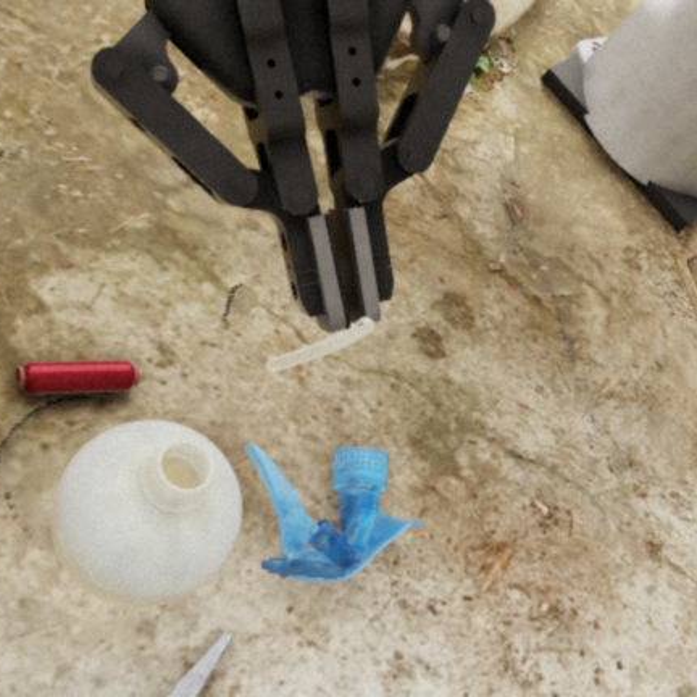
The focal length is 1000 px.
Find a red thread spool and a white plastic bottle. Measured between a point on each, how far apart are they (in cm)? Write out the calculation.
Red thread spool: pixel (99, 375), depth ≈ 48.7 cm
White plastic bottle: pixel (150, 509), depth ≈ 41.2 cm
Gap across the image ≈ 6.9 cm
Depth gap = 48.7 - 41.2 = 7.5 cm
Distance = √(gap across the image² + depth gap²) = √(6.9² + 7.5²) = 10.2 cm
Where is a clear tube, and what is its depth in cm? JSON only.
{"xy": [286, 360], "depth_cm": 38.0}
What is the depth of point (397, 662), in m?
0.508
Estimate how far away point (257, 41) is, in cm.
29.0
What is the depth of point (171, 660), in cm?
45.3
